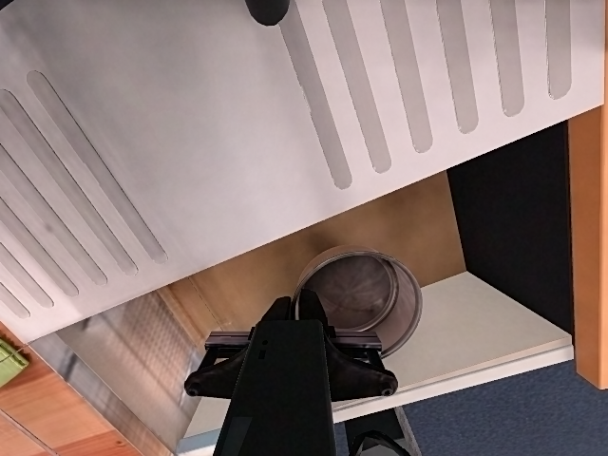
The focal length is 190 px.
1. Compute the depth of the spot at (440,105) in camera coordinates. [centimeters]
8.2 centimetres
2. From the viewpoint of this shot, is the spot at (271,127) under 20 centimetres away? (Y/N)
Y
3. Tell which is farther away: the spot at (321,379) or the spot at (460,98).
the spot at (460,98)
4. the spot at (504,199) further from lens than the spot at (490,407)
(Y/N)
N
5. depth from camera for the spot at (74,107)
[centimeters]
8.2 centimetres
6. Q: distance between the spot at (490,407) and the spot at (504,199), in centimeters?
137.7 centimetres
